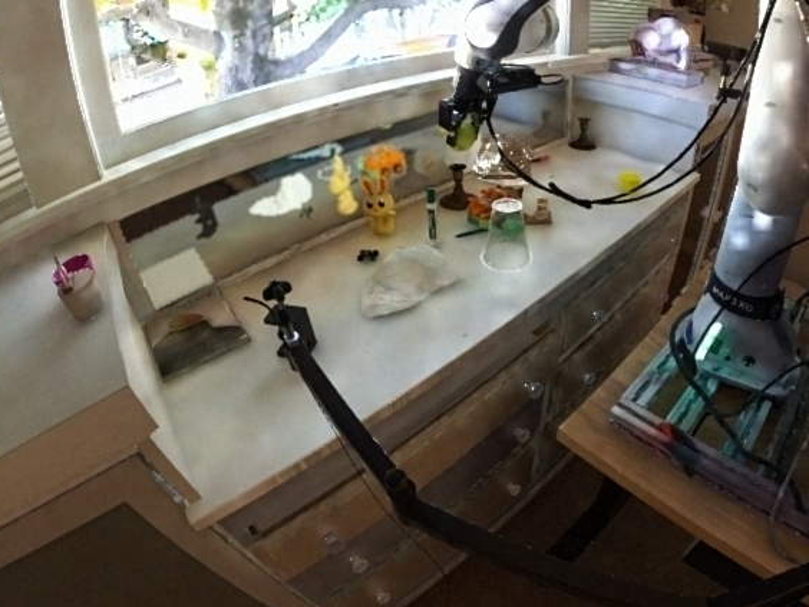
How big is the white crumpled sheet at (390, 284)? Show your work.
Actual size ≈ 15.8 cm
Edges: (361, 301), (442, 255)
Apparent size = √((442 − 361)² + (301 − 255)²) = 93 px
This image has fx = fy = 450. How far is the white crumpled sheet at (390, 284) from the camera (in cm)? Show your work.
Depth = focal length × actual size / apparent size = 450 × 15.8 / 93 = 76.5 cm
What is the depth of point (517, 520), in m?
1.182
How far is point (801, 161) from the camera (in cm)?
39.2
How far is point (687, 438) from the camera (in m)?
0.518
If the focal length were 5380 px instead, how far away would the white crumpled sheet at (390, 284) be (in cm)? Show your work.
Depth = focal length × actual size / apparent size = 5380 × 15.8 / 93 = 914.0 cm
